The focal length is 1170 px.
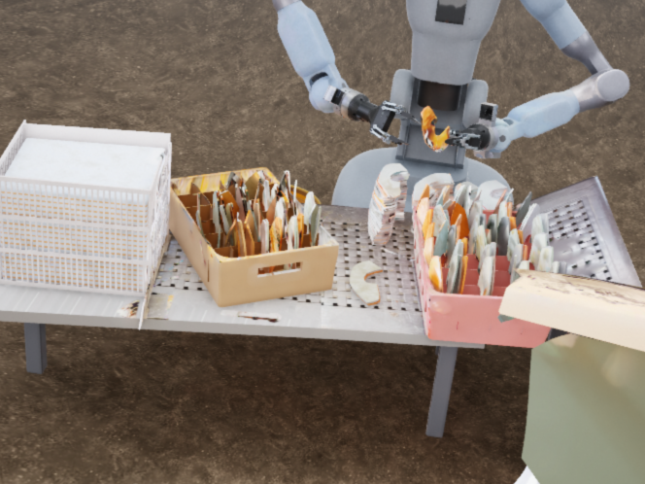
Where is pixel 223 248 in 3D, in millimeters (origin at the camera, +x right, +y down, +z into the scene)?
(-234, 15, 2796)

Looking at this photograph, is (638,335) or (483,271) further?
(483,271)

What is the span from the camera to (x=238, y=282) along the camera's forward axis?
9.086 feet

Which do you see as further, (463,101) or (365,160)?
(365,160)

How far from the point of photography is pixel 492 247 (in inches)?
108.16

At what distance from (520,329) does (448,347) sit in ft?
0.71

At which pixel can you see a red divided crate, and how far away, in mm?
[481, 278], 2720 mm

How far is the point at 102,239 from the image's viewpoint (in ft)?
8.96

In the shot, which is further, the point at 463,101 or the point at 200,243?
the point at 463,101

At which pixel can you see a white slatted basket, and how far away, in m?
(0, 165), 2.717 m

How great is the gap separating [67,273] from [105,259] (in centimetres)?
10.6

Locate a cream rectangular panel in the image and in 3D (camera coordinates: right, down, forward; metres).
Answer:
(642,317), at (0.662, 0.156, 2.413)

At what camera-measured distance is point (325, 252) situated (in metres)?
2.83

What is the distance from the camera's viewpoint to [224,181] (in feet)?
10.23

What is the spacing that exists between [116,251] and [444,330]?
78.6cm

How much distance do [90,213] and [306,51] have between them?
0.73 m

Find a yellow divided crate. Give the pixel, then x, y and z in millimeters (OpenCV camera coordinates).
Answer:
(288, 256), at (-82, 33, 2786)

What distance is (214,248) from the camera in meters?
2.87

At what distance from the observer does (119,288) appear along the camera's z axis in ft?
9.18

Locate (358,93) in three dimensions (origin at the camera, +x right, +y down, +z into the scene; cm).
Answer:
(9.3, -37.8, 300.0)

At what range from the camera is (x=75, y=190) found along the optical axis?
8.740 feet
